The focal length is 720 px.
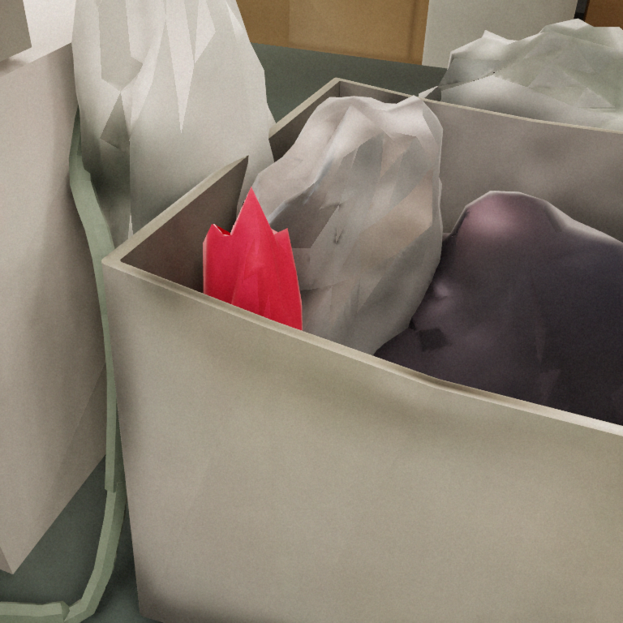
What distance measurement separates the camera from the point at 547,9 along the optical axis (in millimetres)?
1557

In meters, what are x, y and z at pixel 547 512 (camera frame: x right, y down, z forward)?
(0.053, 0.045, 0.161)

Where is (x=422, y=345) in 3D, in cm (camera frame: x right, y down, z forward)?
(3.6, 1.1, 23.3)

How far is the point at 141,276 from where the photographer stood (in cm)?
17.9

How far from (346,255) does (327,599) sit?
0.328 feet

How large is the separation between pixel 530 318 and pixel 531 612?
87 millimetres

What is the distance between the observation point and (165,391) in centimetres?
18.9

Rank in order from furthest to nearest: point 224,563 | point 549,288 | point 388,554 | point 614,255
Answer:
point 614,255 > point 549,288 > point 224,563 > point 388,554

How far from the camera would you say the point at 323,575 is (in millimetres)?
196

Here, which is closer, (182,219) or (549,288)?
(182,219)

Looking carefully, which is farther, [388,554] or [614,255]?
[614,255]

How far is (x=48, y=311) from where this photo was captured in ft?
0.773

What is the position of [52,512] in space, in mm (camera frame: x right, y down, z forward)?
(-94, 73, 259)

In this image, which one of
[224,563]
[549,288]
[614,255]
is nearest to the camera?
[224,563]

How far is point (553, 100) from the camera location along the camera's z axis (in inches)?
12.37

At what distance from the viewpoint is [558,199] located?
0.316 metres

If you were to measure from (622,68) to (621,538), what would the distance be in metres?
0.244

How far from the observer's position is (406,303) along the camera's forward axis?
241 mm

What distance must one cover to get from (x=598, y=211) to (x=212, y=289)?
0.194 m

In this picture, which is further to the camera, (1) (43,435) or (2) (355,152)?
(1) (43,435)

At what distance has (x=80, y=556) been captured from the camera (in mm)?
249

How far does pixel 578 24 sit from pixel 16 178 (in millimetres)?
291

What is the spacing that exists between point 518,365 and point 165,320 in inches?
3.99
